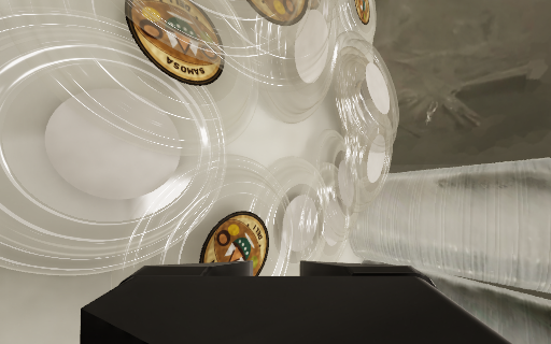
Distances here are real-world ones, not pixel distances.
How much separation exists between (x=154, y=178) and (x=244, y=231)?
76mm

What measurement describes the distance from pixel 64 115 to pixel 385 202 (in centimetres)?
34.8

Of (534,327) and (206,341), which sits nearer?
(206,341)

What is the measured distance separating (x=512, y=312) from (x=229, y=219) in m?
0.358

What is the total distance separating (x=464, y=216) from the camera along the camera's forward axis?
246 millimetres

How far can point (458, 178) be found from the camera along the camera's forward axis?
27.0 cm

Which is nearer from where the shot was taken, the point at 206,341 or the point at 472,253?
the point at 206,341

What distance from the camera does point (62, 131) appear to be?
10.7cm

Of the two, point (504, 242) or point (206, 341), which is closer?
point (206, 341)

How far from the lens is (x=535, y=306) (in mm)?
253

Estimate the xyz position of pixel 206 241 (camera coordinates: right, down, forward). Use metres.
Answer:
(-0.048, 0.048, 0.145)

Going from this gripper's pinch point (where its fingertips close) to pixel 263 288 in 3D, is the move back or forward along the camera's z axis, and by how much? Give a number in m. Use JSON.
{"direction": "back", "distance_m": 0.077}

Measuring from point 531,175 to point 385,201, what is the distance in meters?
0.146

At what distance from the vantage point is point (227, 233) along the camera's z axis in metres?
0.157

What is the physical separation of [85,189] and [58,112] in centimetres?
4.1

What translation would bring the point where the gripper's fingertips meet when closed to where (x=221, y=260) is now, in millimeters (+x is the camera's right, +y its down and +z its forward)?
(-40, 7, 33)

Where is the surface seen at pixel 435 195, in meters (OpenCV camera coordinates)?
(0.207, 0.030, 0.274)

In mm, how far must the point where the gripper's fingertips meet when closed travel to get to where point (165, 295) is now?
88

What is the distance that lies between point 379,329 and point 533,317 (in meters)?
0.378

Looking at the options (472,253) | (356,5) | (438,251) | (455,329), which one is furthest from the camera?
(356,5)

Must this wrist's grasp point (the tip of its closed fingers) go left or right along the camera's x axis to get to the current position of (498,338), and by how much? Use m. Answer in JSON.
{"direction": "right", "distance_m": 0.030}

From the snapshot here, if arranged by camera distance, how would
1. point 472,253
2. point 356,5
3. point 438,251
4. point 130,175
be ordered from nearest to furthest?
point 130,175
point 472,253
point 438,251
point 356,5

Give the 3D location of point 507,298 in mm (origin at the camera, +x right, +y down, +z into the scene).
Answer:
(296, 162, 271)

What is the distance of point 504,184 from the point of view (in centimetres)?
23.5

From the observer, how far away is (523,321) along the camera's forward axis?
0.798 feet

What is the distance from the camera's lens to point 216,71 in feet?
0.514

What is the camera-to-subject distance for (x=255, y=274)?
177 millimetres
